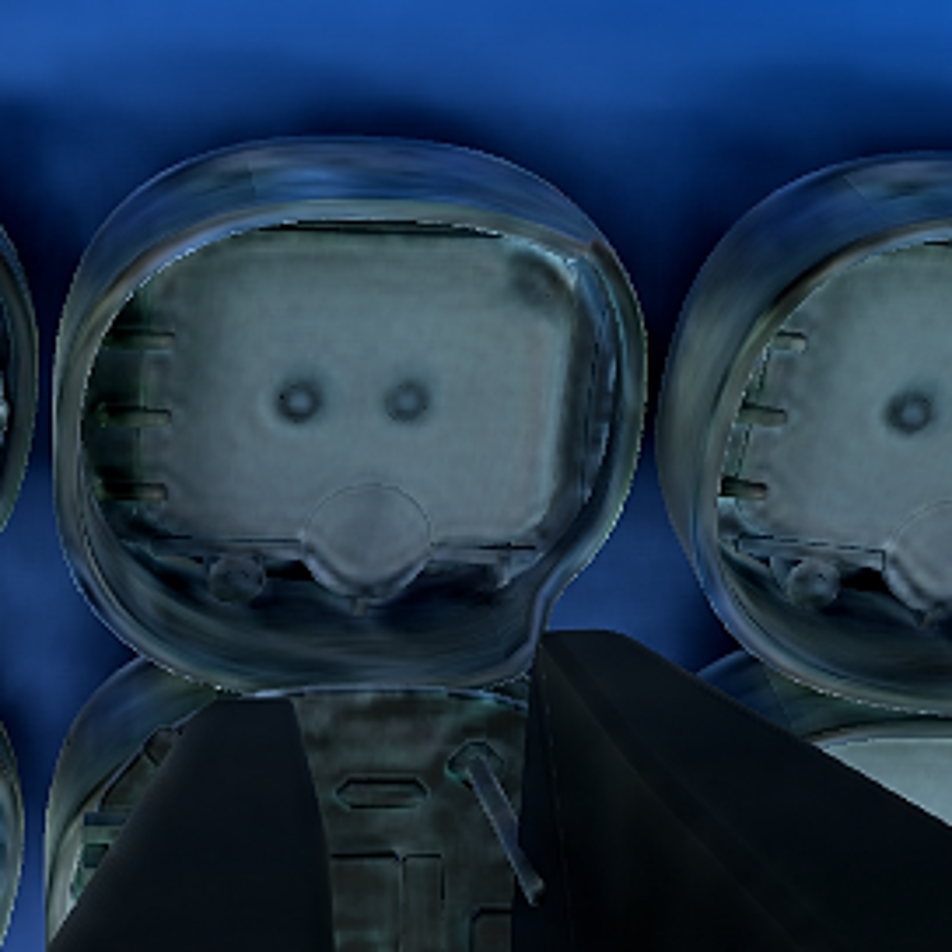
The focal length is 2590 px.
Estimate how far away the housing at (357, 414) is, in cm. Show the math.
Real size ≈ 2.9 cm
Edges: (52, 414), (644, 414)
Size in the image = 644 - 52 = 592 px
Depth = focal length · real size / size in the image = 2590 · 2.9 / 592 = 12.7 cm
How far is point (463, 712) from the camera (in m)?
0.102
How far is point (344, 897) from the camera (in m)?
0.103
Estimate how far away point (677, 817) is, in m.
0.063
